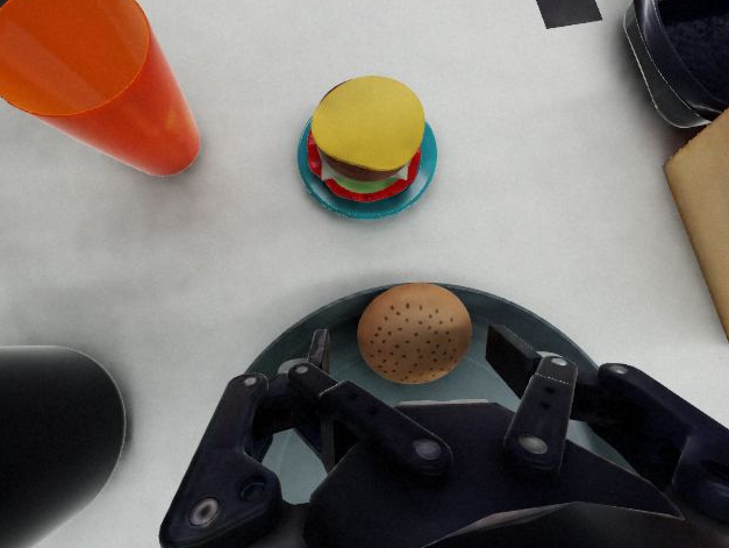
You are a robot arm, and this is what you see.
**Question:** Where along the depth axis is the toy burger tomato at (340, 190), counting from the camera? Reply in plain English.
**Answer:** Around 19.7 centimeters.

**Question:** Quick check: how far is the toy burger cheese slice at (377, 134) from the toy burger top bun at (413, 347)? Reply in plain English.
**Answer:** approx 12.5 centimeters

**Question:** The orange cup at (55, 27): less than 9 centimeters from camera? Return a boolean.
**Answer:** false

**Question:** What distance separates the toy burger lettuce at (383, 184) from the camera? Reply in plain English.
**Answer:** 19.3 centimeters or so.

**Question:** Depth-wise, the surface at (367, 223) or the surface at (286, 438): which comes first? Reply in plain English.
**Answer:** The nearer one is the surface at (286, 438).

